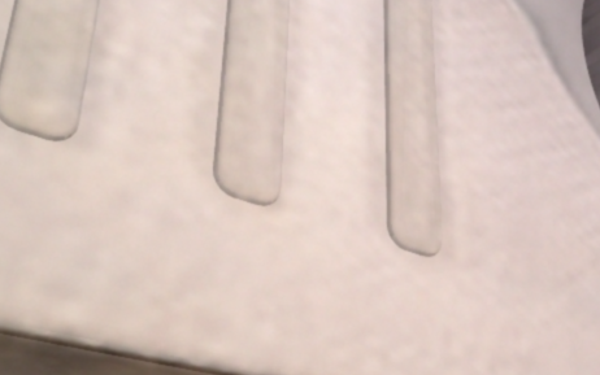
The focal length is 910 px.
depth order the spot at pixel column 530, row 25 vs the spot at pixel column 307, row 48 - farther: spot at pixel column 530, row 25
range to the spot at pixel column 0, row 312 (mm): 62
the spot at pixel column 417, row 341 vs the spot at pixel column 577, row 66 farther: spot at pixel column 577, row 66
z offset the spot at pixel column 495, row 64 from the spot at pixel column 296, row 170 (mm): 22
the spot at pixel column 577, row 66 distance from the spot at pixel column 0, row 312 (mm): 79
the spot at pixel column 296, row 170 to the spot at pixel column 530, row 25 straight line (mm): 45
